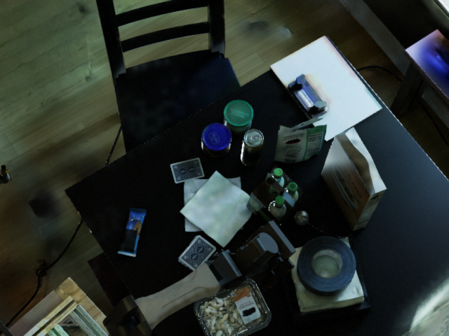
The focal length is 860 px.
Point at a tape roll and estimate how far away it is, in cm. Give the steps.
Position in the image: (339, 285)
Edge pixels: (312, 293), (339, 239)
Apparent size = √((339 − 312)² + (293 − 239)²) = 60 px
Real size ≈ 16.1 cm
Distance = focal length × real size ÷ apparent size = 860 × 16.1 ÷ 60 = 230.8 cm
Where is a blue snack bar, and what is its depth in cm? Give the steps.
Position in the image: (130, 226)
Edge pixels: (126, 254), (137, 208)
Apparent size = √((137 − 126)² + (254 − 208)²) = 47 px
Real size ≈ 13.7 cm
Distance = focal length × real size ÷ apparent size = 860 × 13.7 ÷ 47 = 250.7 cm
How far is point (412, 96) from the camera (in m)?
3.289
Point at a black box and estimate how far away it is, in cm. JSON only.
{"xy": [285, 279], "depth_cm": 234.6}
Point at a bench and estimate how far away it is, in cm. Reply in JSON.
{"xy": [430, 49], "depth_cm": 302.3}
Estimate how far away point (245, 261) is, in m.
1.896
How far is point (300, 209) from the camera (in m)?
2.465
